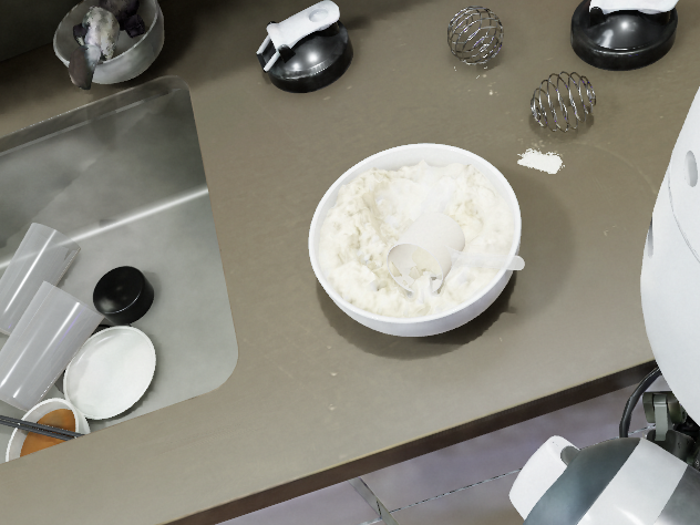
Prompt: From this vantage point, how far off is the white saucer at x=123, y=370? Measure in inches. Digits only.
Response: 34.3

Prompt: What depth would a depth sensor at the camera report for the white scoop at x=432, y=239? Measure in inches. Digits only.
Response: 21.5

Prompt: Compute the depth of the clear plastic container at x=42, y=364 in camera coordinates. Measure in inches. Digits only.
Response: 33.1

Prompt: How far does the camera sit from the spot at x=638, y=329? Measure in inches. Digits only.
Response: 22.1

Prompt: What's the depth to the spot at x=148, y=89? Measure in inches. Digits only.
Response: 33.2

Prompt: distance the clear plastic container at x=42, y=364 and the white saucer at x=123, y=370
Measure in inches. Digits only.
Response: 3.5

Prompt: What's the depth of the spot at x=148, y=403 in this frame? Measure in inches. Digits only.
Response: 33.3

